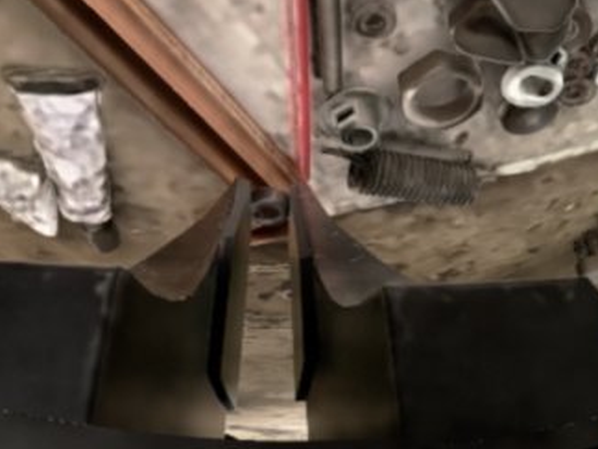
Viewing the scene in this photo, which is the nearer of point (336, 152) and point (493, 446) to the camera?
point (493, 446)

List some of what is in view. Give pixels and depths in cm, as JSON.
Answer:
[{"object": "dark coil spring", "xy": [410, 172], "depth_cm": 15.7}, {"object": "long grey pin", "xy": [329, 52], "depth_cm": 12.2}]

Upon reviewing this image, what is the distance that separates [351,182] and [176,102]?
0.066 meters

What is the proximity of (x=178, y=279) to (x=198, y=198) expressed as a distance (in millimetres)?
122

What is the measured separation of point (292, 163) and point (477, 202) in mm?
85

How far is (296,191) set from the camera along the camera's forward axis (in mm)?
130

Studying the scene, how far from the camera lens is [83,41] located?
0.359ft

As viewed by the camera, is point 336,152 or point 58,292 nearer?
point 58,292

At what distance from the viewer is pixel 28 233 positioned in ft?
0.721

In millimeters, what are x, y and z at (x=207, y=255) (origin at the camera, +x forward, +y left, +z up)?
(88, 17, -6)

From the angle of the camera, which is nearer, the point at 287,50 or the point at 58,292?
the point at 58,292

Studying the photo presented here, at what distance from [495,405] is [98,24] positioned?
0.121 metres

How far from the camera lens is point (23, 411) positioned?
2.7 centimetres

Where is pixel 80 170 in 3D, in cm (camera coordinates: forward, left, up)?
(16.2, 8.0, 1.9)

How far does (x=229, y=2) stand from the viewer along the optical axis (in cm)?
11.5

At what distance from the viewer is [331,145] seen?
16.5 cm

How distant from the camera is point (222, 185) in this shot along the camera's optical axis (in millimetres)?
186

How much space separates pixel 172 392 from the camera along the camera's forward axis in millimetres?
53
